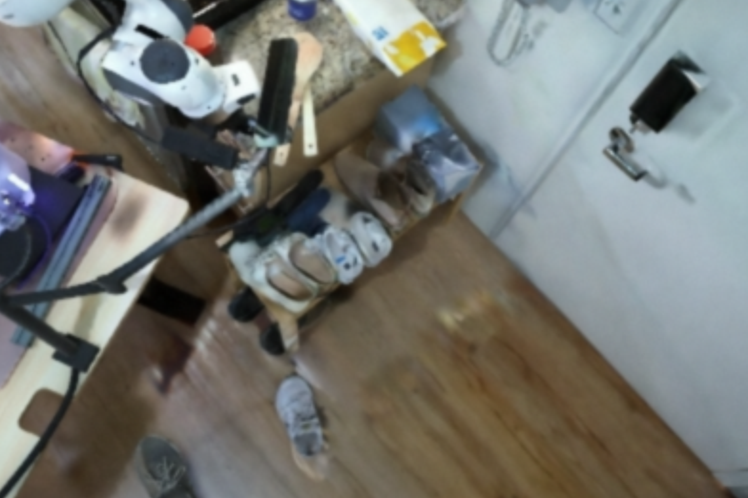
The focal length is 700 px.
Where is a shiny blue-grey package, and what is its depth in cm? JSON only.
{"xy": [399, 124], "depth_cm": 175.9}
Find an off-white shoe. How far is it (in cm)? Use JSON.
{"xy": [262, 275], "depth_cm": 165.6}
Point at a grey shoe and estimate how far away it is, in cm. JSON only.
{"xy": [176, 497], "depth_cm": 187.4}
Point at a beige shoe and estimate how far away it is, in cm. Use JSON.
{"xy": [346, 168], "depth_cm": 178.0}
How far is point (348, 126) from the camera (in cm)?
183.0
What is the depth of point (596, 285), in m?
1.961
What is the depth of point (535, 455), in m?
2.063
